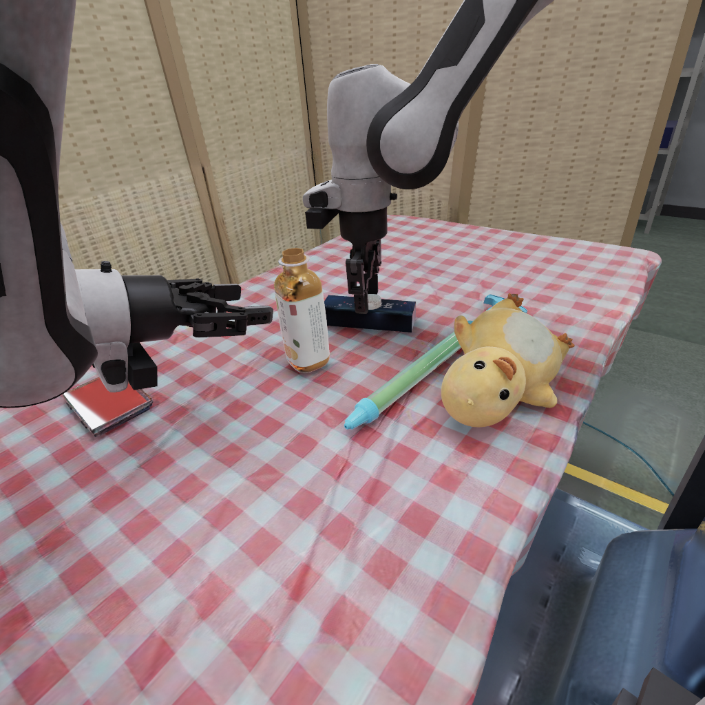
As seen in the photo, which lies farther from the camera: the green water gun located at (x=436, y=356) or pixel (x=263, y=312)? the green water gun located at (x=436, y=356)
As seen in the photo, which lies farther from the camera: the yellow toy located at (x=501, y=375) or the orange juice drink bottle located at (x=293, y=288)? the orange juice drink bottle
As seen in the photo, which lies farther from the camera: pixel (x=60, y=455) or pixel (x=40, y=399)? pixel (x=60, y=455)
